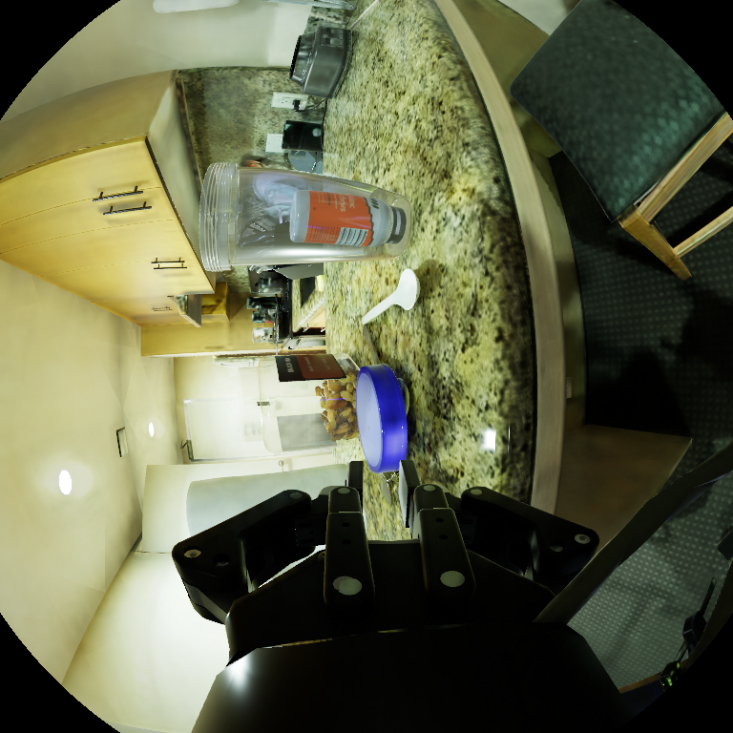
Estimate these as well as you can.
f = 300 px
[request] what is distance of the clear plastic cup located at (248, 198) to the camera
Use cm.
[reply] 20 cm
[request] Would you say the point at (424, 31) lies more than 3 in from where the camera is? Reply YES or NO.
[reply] YES
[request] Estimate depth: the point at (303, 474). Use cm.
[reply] 49 cm
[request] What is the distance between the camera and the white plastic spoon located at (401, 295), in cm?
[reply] 29 cm
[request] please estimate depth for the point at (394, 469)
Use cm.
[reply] 29 cm
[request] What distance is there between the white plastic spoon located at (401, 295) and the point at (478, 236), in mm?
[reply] 114 mm
